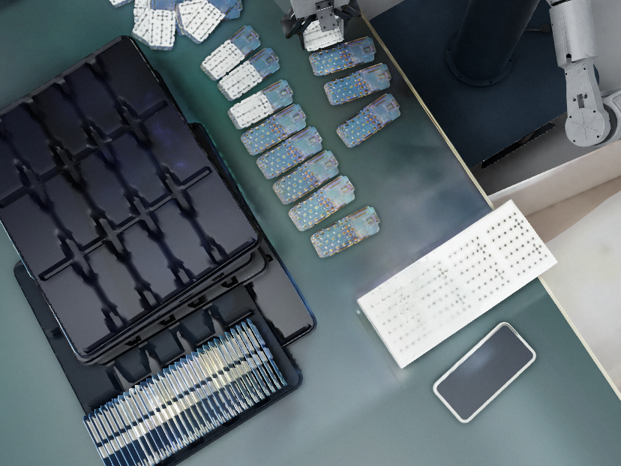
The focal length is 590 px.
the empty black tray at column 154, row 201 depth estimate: 95 centimetres
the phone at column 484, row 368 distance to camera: 96 centimetres
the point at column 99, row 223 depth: 96 centimetres
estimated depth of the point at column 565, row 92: 163 centimetres
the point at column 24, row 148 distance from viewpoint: 99 centimetres
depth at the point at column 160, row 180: 96 centimetres
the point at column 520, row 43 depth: 167 centimetres
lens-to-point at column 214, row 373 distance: 96 centimetres
